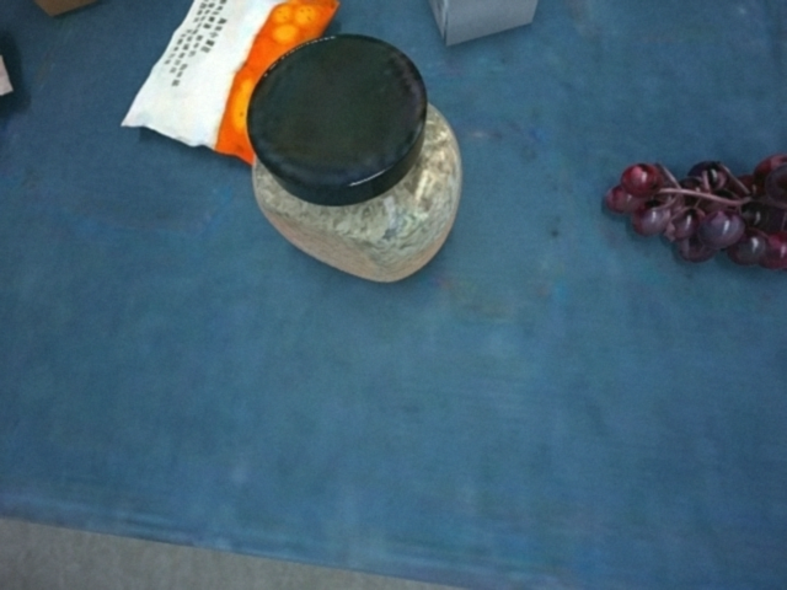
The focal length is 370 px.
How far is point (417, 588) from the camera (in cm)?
83.6
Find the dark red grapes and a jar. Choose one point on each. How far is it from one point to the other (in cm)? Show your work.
Dark red grapes: pixel (715, 213), depth ≈ 18.7 cm
Jar: pixel (407, 236), depth ≈ 15.1 cm
Offset in the image plane ≈ 15.7 cm
Depth offset = 18.7 - 15.1 = 3.6 cm
Total distance = √(offset in the image plane² + depth offset²) = √(15.7² + 3.6²) = 16.1 cm
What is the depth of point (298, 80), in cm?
13.4
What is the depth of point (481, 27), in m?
0.247
